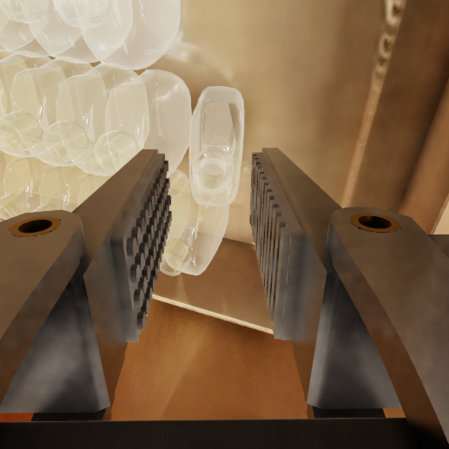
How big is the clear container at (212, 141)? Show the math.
Physical size ≈ 4.1 cm
Edge pixels: (214, 206), (218, 86)
Size in the image = √((218 − 214)² + (206 − 86)²) = 120 px
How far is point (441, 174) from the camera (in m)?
0.093
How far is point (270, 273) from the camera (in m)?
0.070
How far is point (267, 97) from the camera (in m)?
0.132
